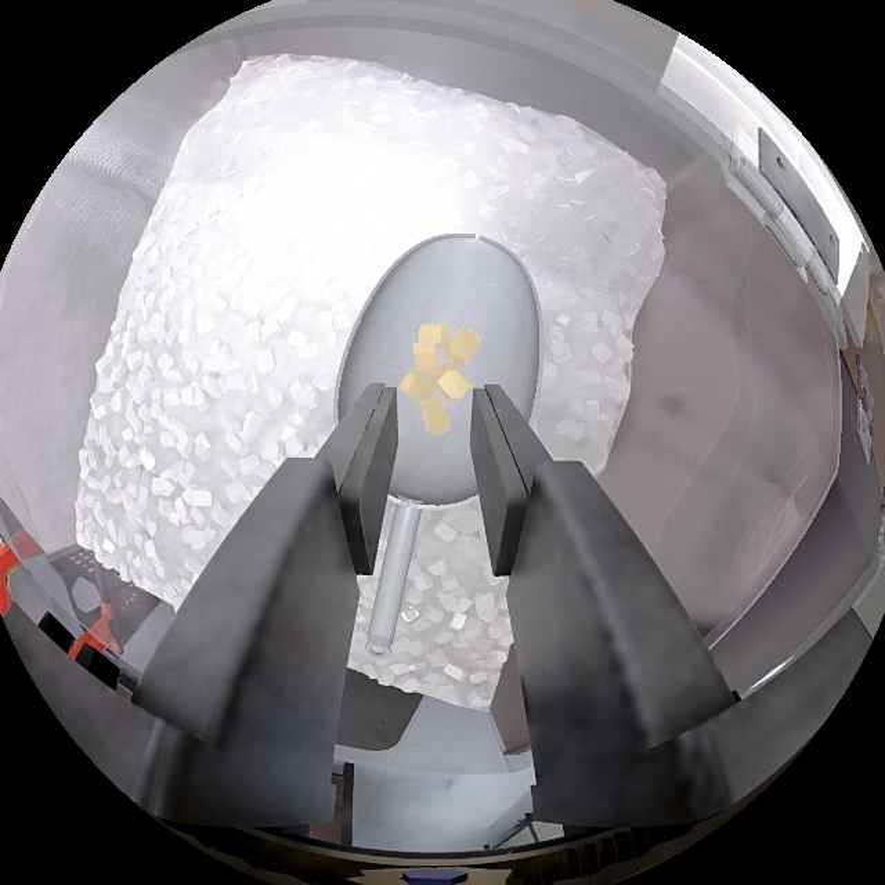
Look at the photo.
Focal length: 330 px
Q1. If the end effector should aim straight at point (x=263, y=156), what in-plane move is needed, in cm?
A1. 10.3 cm left, 13.0 cm up.

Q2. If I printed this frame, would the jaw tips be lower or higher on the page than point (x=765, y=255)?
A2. Lower.

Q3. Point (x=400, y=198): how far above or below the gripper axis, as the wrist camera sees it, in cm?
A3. 8.6 cm up.

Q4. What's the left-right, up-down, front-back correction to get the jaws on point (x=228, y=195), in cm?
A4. 12.6 cm left, 10.8 cm up, 10.2 cm forward.

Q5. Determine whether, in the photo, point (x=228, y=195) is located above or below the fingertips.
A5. Above.

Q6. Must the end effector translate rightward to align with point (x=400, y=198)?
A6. No.

